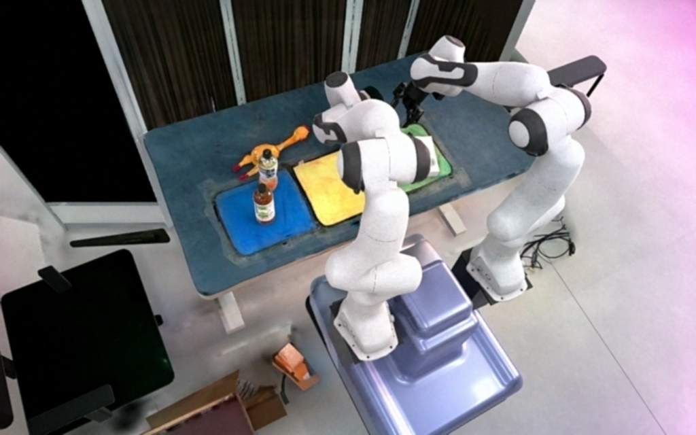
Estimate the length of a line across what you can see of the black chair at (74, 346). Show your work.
Real size: about 53.6 cm
Endpoints: (57, 270), (92, 421)
Apparent size = sqrt((92 - 57)^2 + (421 - 270)^2) = 155 px
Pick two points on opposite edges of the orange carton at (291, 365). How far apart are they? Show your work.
Real size: about 21.1 cm
Endpoints: (279, 349), (309, 387)
Apparent size = sqrt((309 - 279)^2 + (387 - 349)^2) = 48 px
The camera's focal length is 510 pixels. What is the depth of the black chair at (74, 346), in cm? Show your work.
Depth = focal length * real size / apparent size = 510 * 53.6 / 155 = 176.4 cm
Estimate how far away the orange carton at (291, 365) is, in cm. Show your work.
Depth = focal length * real size / apparent size = 510 * 21.1 / 48 = 224.2 cm
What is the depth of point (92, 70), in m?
1.64
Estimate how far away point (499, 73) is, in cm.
128.9
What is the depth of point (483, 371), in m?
1.94
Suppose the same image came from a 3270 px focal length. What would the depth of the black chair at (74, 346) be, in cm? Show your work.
Depth = focal length * real size / apparent size = 3270 * 53.6 / 155 = 1130.8 cm
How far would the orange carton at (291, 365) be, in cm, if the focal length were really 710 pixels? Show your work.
Depth = focal length * real size / apparent size = 710 * 21.1 / 48 = 312.1 cm
